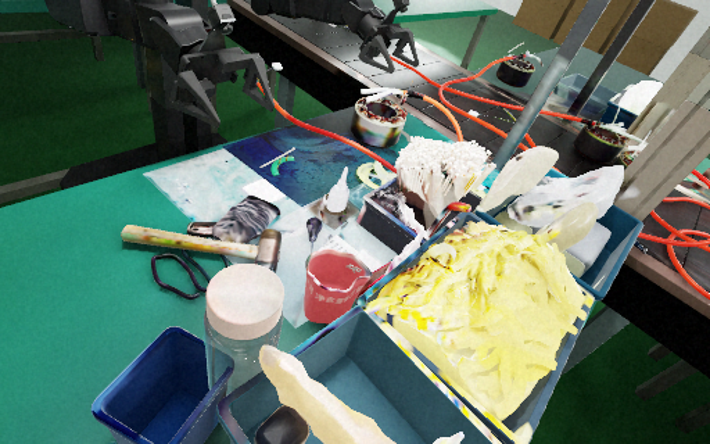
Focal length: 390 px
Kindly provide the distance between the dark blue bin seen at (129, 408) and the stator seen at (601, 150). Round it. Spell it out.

one hundred nineteen centimetres

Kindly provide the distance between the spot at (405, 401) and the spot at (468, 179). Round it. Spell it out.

thirty-three centimetres

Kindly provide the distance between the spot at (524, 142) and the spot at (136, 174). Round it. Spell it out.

ninety-six centimetres

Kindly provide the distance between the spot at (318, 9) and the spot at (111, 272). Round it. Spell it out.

seventy-seven centimetres

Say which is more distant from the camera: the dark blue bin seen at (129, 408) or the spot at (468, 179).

the spot at (468, 179)

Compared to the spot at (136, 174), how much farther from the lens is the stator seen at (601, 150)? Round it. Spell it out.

forty-two centimetres

